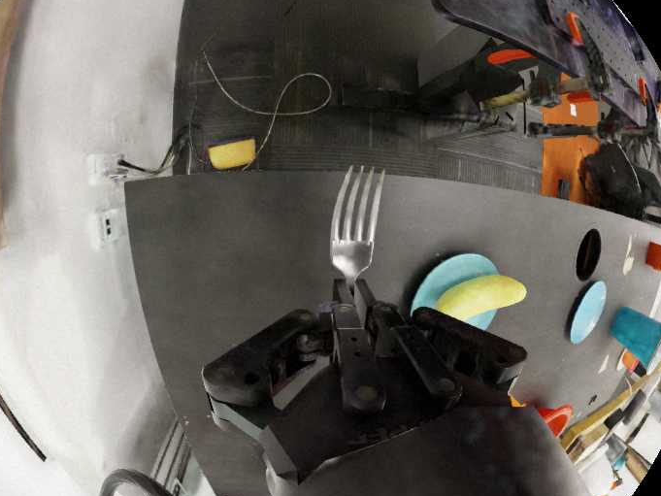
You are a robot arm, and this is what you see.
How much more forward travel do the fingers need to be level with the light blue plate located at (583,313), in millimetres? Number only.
46

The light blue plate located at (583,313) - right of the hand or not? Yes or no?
Yes.

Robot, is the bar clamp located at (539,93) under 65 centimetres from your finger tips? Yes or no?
Yes.

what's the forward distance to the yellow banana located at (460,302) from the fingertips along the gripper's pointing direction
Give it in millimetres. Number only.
16

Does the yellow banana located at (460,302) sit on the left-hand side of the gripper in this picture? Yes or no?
No.

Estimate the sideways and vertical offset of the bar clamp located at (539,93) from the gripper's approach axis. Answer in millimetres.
276 right; 207 up

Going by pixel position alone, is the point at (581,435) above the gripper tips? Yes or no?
No.

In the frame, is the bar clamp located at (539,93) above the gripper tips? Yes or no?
Yes.

